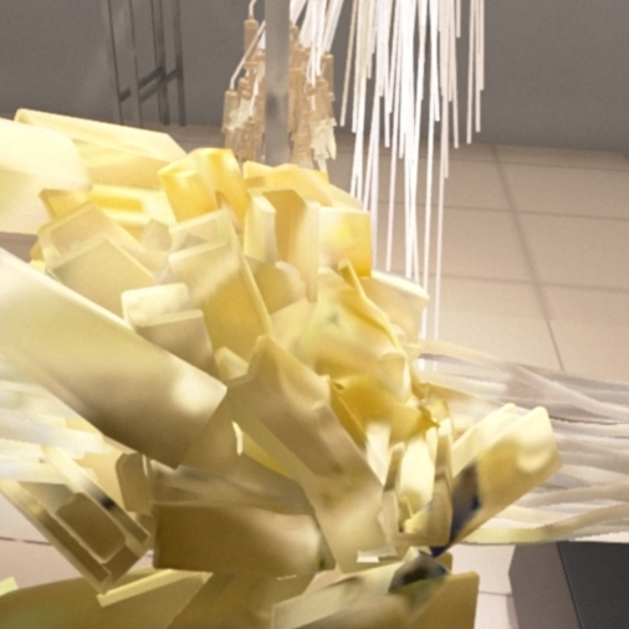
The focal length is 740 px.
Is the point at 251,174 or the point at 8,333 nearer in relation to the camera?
the point at 8,333

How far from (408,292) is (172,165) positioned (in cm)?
8.9

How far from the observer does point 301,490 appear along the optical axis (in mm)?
122

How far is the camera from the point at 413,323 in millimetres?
174

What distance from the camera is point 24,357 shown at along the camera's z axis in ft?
0.290

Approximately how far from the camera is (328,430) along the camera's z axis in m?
0.114

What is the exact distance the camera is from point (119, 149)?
137mm

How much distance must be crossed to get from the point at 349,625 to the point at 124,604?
5.3 cm

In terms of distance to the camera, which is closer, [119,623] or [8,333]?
[8,333]

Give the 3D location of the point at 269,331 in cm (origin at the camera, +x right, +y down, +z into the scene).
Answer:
(-0.7, 0.3, 11.7)

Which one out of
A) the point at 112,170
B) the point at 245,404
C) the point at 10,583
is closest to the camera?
the point at 245,404

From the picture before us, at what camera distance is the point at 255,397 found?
0.345ft

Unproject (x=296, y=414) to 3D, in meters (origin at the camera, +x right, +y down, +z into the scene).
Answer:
(-0.003, 0.015, 0.109)

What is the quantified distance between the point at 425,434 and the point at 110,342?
0.215ft

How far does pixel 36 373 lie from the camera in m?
0.089

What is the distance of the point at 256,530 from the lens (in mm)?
116

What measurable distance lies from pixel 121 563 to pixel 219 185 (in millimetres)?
65

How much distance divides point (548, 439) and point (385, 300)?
0.159 feet

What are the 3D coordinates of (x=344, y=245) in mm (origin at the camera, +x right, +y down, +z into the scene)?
(6, -14, 150)

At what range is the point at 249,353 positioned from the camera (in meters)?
0.115

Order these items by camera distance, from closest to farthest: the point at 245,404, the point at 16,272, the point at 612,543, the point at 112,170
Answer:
1. the point at 16,272
2. the point at 245,404
3. the point at 112,170
4. the point at 612,543

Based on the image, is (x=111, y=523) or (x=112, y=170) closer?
(x=111, y=523)

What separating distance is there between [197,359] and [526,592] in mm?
999
